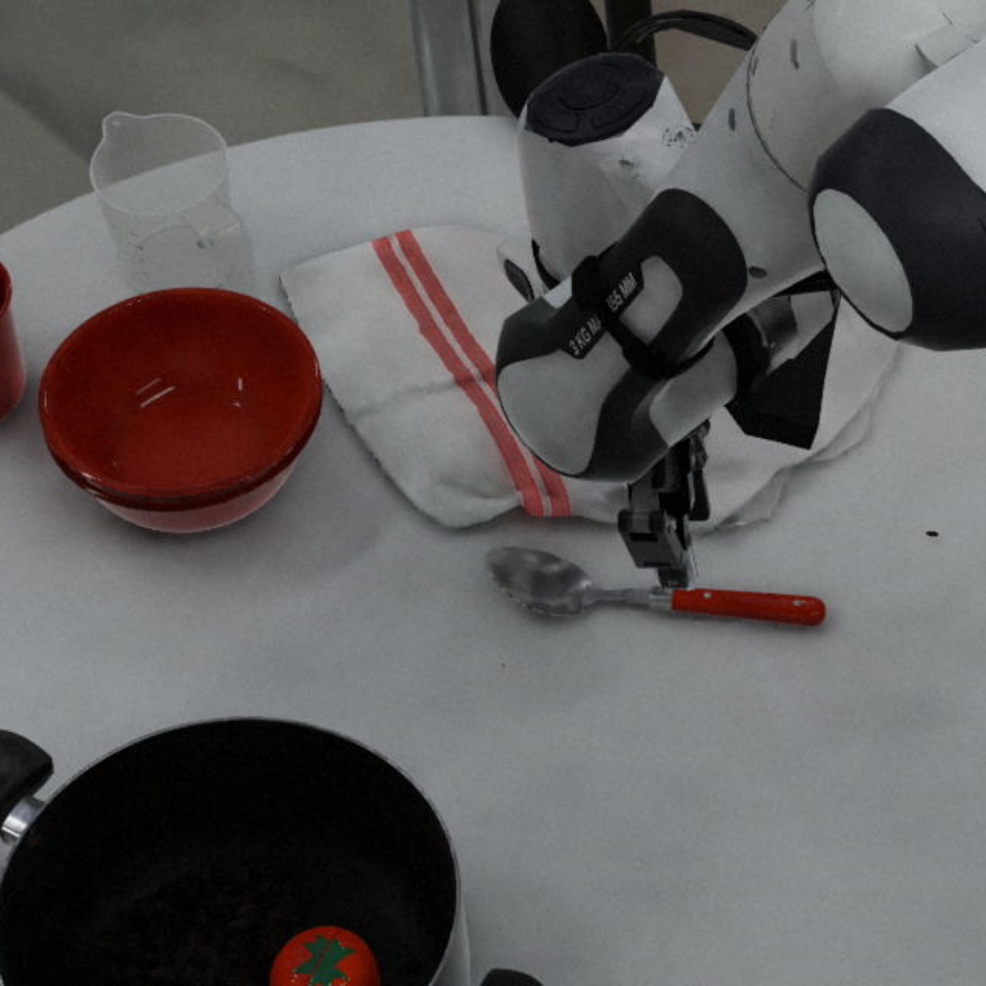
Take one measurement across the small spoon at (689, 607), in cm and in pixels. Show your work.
Physical size ≈ 18.0 cm
Edges: (490, 573), (806, 627)
Size in pixels = √((806 - 490)² + (627 - 573)²) = 321 px
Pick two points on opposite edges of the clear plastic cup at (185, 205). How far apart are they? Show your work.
Physical size ≈ 7.5 cm
Edges: (108, 226), (230, 194)
Size in pixels = √((230 - 108)² + (226 - 194)²) = 126 px
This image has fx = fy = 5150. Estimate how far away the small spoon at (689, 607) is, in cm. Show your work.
Depth = focal length · physical size / size in pixels = 5150 · 18.0 / 321 = 288.8 cm
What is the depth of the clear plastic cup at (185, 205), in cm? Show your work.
Depth = focal length · physical size / size in pixels = 5150 · 7.5 / 126 = 306.5 cm
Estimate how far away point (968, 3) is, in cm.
220.5
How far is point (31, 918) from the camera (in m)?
2.728
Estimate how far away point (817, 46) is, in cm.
221.8
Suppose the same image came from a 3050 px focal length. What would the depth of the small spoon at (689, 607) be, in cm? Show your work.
Depth = focal length · physical size / size in pixels = 3050 · 18.0 / 321 = 171.0 cm
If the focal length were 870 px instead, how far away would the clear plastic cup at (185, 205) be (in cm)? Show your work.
Depth = focal length · physical size / size in pixels = 870 · 7.5 / 126 = 51.8 cm
